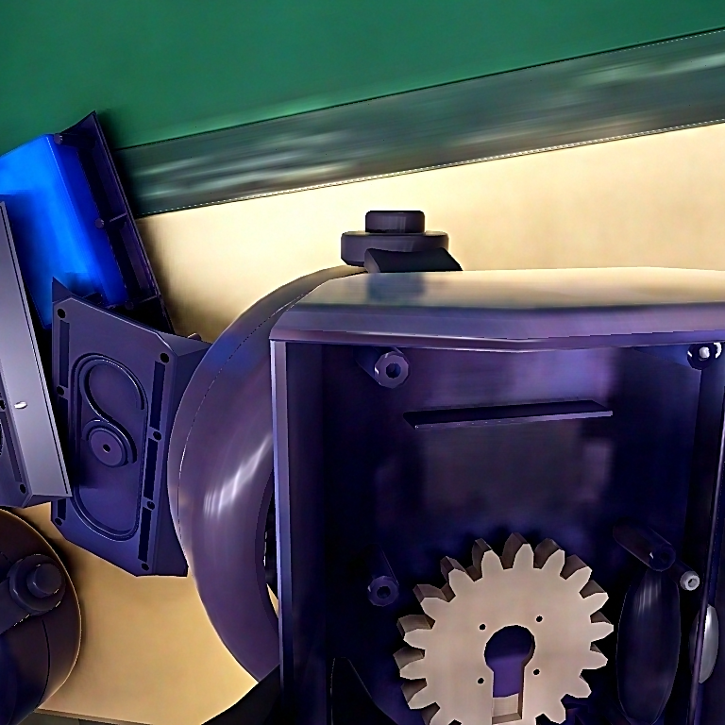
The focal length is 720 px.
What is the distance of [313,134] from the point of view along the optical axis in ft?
1.257

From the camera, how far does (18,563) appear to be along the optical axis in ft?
1.508

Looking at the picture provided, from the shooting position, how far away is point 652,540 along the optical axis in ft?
0.546

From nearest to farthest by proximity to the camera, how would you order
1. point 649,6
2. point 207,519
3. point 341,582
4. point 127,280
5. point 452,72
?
1. point 341,582
2. point 207,519
3. point 649,6
4. point 452,72
5. point 127,280

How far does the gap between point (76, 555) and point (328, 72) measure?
0.361 m

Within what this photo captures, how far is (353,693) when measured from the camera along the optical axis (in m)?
0.128

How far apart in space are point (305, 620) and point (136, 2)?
0.385 meters

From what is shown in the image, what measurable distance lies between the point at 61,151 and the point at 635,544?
0.372 metres

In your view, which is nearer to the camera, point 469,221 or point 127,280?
point 469,221

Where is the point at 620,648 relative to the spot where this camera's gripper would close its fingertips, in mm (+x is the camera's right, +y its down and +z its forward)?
(73, 0, 19)

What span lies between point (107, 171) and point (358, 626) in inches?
13.74

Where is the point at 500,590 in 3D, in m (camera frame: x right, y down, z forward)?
(0.032, 0.052, 0.165)

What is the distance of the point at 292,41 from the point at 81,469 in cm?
27.4

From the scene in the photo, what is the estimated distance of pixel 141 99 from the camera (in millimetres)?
414

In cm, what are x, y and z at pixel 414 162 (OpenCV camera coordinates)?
(2.7, -10.2, 36.8)

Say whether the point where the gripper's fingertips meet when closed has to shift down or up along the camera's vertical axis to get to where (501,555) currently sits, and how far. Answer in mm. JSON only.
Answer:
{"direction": "up", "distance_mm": 22}

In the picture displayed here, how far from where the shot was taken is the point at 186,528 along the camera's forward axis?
0.740 feet

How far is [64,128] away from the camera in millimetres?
436

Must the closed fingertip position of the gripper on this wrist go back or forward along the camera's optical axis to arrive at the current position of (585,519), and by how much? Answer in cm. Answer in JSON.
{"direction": "forward", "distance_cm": 2.4}

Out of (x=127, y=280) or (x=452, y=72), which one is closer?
(x=452, y=72)

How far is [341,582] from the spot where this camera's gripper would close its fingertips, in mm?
22

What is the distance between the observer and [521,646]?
0.172m

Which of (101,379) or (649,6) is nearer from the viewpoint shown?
(649,6)

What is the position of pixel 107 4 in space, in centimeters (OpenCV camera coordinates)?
(-14.5, -20.3, 40.9)

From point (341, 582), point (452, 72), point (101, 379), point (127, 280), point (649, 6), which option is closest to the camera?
point (341, 582)

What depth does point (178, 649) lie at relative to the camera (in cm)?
48.8

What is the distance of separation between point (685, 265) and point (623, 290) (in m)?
0.239
